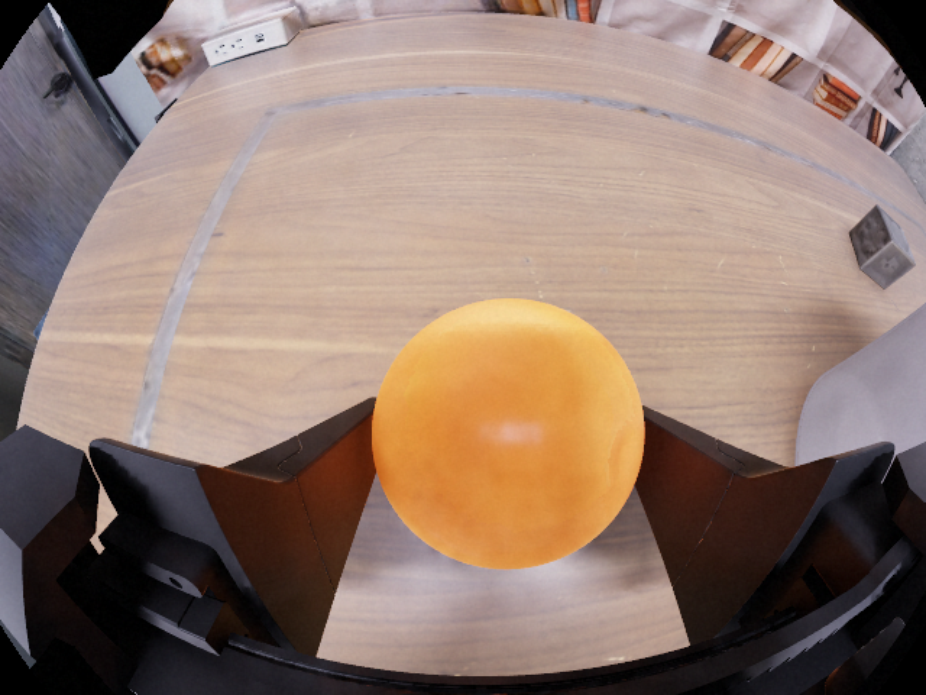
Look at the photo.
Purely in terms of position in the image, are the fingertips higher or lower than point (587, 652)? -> higher
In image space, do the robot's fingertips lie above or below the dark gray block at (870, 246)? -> below
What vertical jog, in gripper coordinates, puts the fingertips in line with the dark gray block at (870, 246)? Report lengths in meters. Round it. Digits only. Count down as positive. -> -0.08
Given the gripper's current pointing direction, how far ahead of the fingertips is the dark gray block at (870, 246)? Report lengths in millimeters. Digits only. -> 128
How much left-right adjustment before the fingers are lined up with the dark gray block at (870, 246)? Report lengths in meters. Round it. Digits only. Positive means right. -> 0.38
